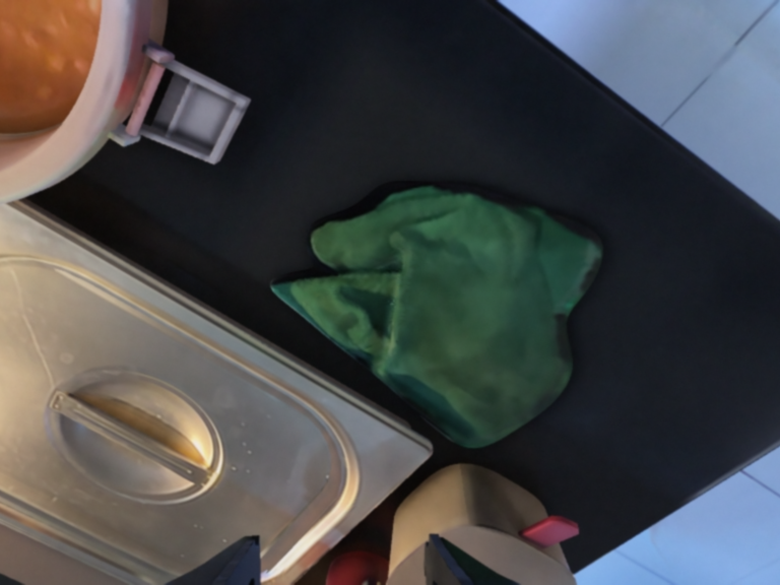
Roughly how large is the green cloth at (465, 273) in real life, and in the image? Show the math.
Real size ≈ 14.1 cm
Opposite edges: (378, 377), (525, 202)
Apparent size = sqrt((525 - 378)^2 + (377 - 202)^2) = 229 px
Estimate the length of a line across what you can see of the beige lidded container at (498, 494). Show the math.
Real size ≈ 9.9 cm
Opposite edges: (393, 527), (528, 491)
Apparent size = sqrt((528 - 393)^2 + (527 - 491)^2) = 140 px
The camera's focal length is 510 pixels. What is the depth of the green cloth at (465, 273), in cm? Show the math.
Depth = focal length * real size / apparent size = 510 * 14.1 / 229 = 31.4 cm
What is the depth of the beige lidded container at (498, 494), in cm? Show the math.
Depth = focal length * real size / apparent size = 510 * 9.9 / 140 = 36.1 cm
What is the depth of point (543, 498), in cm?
37.0
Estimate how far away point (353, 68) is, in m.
0.255
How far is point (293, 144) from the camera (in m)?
0.275
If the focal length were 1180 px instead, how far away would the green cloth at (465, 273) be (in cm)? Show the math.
Depth = focal length * real size / apparent size = 1180 * 14.1 / 229 = 72.7 cm
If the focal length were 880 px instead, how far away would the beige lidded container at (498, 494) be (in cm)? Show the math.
Depth = focal length * real size / apparent size = 880 * 9.9 / 140 = 62.2 cm
